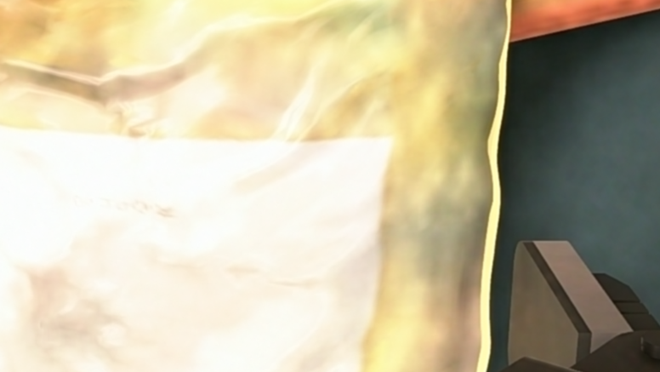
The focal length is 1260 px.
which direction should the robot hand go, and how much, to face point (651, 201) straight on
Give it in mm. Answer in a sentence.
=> The planar move that aligns the end effector with point (651, 201) is 70 millimeters to the right and 8 millimeters up.
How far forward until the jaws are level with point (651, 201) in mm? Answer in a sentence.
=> For the fingertips to be even with point (651, 201), the arm must advance 19 millimeters.
